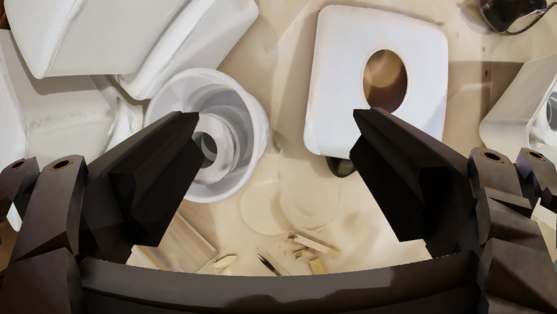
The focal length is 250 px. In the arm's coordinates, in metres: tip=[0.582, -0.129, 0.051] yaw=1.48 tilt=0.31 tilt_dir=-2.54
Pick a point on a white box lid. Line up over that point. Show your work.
White box lid: at (427, 83)
Spot straight below the gripper: (302, 120)
Offset right in the image ≈ 0.106 m
Offset up in the image ≈ 0.033 m
Image right, in the arm's axes = (cos(yaw), sin(yaw)) = (cos(1.48), sin(1.48)) = (0.091, 0.996)
Image up, in the arm's axes = (-sin(yaw), cos(yaw)) = (-0.996, 0.091)
Move = offset right × image right + offset up × image up = 0.106 × (0.091, 0.996) + 0.033 × (-0.996, 0.091) = (-0.023, 0.109) m
Target = tip + move = (0.582, -0.129) + (-0.023, 0.109) = (0.559, -0.020) m
Distance to move = √((-0.023)² + 0.109²) = 0.111 m
Lined up before the move (within 0.02 m)? 0.111 ≥ 0.02, so no
